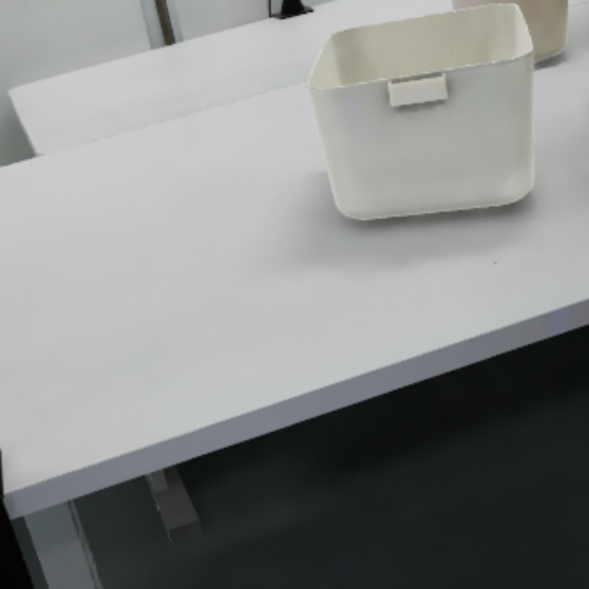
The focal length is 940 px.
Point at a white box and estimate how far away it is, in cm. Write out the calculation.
Position in the image: (371, 100)
Endpoints: (318, 133), (533, 98)
Size in the image = √((533 − 318)² + (133 − 98)²) = 218 px
True size ≈ 17.8 cm
Distance = focal length × true size ÷ size in the image = 940 × 17.8 ÷ 218 = 76.8 cm
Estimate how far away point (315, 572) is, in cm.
154.0
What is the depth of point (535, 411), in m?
1.801
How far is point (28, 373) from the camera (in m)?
0.738
